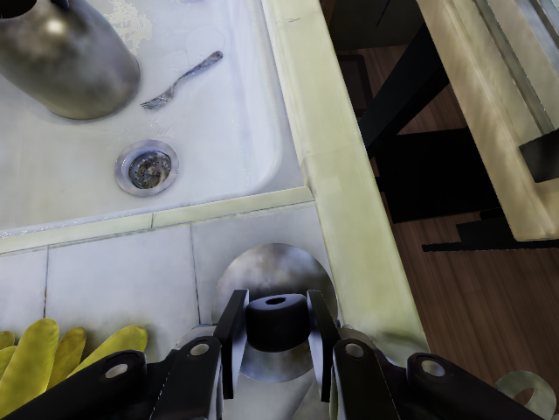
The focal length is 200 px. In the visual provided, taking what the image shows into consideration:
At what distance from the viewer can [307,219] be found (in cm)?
17.0

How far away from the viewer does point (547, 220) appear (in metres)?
0.172

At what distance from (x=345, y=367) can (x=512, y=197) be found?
25.9 cm

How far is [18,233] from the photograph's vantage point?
17.4 centimetres

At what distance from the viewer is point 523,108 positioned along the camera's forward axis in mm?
181

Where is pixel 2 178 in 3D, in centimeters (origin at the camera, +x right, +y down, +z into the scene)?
(-45.4, -5.2, 32.0)

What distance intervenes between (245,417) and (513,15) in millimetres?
402

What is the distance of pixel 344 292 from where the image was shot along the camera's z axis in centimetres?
15.4

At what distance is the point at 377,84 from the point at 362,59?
0.729ft

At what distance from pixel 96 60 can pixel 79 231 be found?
1.059ft

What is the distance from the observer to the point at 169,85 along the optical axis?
0.402 meters

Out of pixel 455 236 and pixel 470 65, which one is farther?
pixel 455 236

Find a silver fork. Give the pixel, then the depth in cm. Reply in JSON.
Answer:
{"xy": [170, 90], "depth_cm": 39.2}

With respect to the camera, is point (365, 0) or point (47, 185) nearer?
point (47, 185)

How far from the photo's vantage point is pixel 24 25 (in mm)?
263

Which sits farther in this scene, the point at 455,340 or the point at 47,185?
the point at 455,340

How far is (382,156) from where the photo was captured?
39.40 inches

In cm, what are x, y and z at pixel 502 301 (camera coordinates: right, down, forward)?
(121.4, 49.6, 106.3)
